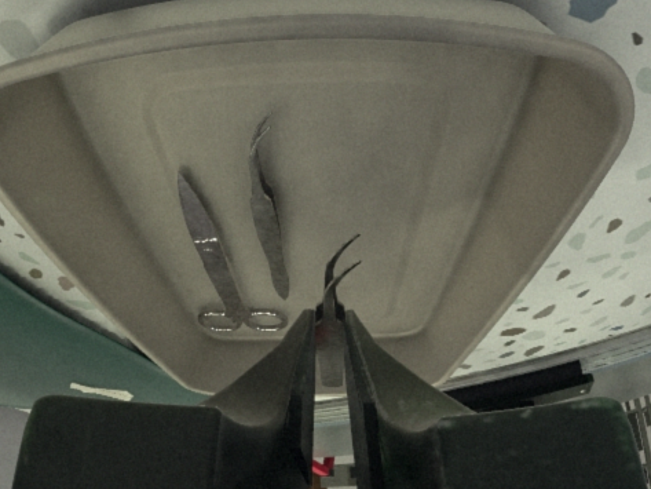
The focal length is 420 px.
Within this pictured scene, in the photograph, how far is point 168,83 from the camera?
4.39 inches

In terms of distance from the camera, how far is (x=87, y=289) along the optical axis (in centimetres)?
13.6

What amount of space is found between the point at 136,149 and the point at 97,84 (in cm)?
2.9

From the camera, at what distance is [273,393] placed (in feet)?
0.251

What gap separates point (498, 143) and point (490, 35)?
0.258 feet

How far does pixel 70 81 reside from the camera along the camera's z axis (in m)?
0.107

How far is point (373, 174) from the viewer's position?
0.145 metres

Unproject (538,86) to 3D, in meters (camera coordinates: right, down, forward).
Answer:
(0.063, -0.048, 0.107)

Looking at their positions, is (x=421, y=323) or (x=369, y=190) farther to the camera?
(x=421, y=323)

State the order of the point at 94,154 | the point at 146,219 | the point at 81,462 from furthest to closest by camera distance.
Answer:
1. the point at 146,219
2. the point at 94,154
3. the point at 81,462

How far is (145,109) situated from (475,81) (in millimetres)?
101

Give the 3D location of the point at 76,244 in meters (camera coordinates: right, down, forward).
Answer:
(-0.086, -0.001, 0.127)

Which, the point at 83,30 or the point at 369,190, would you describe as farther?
the point at 369,190

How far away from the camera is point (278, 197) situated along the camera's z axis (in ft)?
0.507

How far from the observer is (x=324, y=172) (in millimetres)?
144

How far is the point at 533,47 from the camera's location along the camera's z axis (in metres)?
0.063

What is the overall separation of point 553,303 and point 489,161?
0.157m
